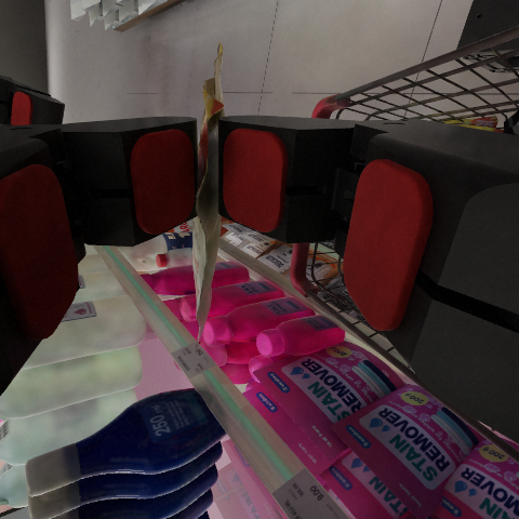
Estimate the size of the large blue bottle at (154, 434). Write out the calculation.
Real size ≈ 13.1 cm
Edge pixels: (80, 465), (211, 412)
Apparent size = sqrt((211 - 80)^2 + (465 - 412)^2) = 141 px
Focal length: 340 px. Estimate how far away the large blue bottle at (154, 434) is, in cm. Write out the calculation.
Distance = focal length * real size / apparent size = 340 * 13.1 / 141 = 31.6 cm
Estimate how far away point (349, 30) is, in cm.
130.9
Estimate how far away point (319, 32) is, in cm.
142.5
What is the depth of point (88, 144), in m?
0.105
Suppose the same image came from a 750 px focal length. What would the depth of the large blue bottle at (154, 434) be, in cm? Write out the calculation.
Distance = focal length * real size / apparent size = 750 * 13.1 / 141 = 69.7 cm
